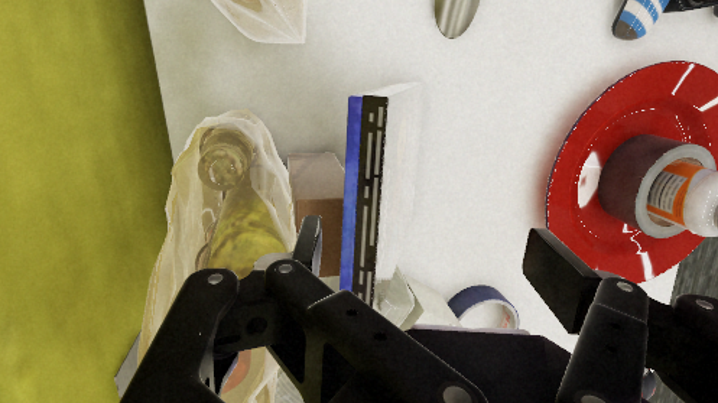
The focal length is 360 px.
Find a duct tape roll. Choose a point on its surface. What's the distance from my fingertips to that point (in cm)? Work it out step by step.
Where the fingertips would meet: at (418, 228), depth ≈ 16.5 cm
Duct tape roll: at (633, 155), depth ≈ 38.0 cm
Forward = object depth - fingertip depth = 38.0 - 16.5 = 21.5 cm
Right of the fingertips ≈ 26.3 cm
Down from the fingertips ≈ -3.2 cm
Distance = √(forward² + right² + down²) = √(21.5² + 26.3² + (-3.2)²) = 34.1 cm
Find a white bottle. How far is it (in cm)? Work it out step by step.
Location: (699, 192)
Edges: (681, 227), (707, 168)
Span in the image = √((707 - 681)² + (227 - 168)²) = 64 px
Actual span ≈ 6.0 cm
Depth = focal length · actual span / span in the image = 360 · 6.0 / 64 = 33.8 cm
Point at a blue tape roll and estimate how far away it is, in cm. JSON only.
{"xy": [478, 293], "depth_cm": 39.8}
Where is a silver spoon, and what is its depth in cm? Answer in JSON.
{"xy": [460, 6], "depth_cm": 31.0}
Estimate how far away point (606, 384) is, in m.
0.068
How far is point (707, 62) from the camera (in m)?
0.403
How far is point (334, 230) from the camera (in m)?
0.235
